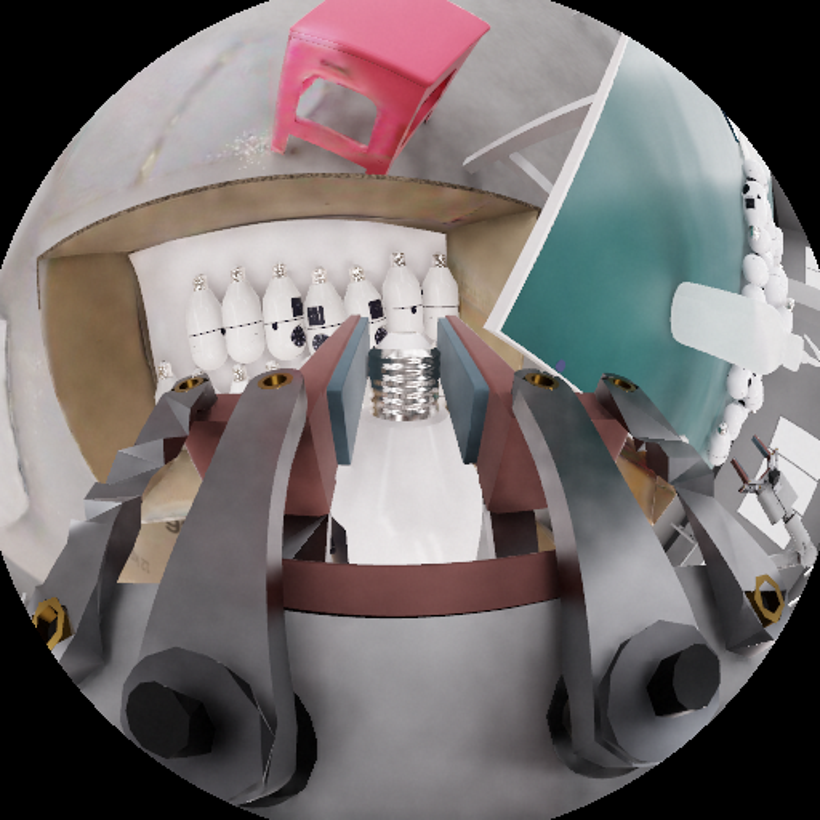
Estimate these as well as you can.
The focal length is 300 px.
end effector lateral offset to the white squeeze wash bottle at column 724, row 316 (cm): 30.5 to the right
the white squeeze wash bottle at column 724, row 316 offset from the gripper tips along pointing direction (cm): 6.5
